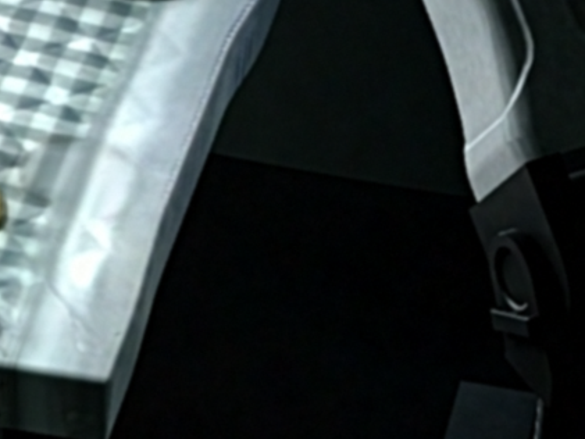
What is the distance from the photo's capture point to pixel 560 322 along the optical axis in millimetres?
1636

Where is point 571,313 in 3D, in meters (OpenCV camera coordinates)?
(0.104, 0.035, 1.625)

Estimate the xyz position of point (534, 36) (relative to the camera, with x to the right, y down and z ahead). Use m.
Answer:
(0.091, -0.069, 1.646)

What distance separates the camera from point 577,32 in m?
1.65

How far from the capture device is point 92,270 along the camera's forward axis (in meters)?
1.83

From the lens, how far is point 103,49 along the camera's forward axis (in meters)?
1.95

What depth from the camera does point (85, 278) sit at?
1.83m

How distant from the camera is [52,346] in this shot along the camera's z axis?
70.56 inches

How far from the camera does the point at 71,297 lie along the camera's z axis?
181.7 cm

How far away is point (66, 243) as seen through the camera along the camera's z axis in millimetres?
1844

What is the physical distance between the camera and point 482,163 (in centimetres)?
165.9
